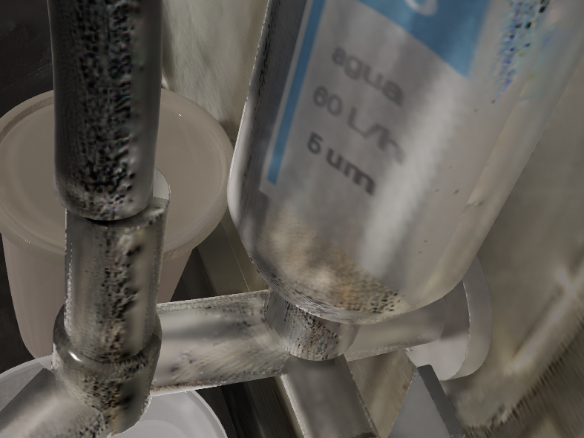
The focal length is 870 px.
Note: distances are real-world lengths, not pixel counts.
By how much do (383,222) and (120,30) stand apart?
6.0cm

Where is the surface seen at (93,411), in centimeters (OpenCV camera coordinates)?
(-4.9, 4.7, 21.9)

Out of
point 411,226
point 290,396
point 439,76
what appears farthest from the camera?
point 290,396

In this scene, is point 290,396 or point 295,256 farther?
point 290,396

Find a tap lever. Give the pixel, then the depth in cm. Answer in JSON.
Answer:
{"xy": [422, 417], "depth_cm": 18.9}

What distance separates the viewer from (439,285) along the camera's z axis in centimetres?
18.8

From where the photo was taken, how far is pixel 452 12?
0.133m

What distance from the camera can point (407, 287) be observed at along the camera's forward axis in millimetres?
183

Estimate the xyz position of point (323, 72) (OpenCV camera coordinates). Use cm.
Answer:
(0.5, -2.6, 15.1)

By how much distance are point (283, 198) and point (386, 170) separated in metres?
0.026

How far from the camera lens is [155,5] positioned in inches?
6.03

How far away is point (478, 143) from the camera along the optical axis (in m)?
0.154

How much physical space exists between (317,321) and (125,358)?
48mm

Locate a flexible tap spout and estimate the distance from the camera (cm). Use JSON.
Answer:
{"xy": [95, 32], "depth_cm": 15.0}

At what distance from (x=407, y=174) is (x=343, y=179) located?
1.2 cm

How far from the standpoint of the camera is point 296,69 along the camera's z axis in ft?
0.515

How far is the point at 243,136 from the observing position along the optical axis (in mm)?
184

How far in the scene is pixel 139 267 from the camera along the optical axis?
0.623 feet

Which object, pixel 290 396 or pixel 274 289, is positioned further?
pixel 290 396
